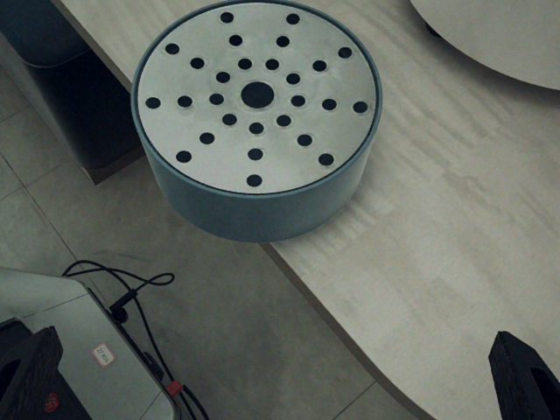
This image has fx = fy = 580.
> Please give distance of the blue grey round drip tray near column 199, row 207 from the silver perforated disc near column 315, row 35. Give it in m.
0.105 m
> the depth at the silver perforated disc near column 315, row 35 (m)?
0.289 m
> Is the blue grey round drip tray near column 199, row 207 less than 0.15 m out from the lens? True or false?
false
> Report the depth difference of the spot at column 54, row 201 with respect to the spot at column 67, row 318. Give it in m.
0.359 m
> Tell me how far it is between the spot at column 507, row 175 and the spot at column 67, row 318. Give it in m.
0.625 m
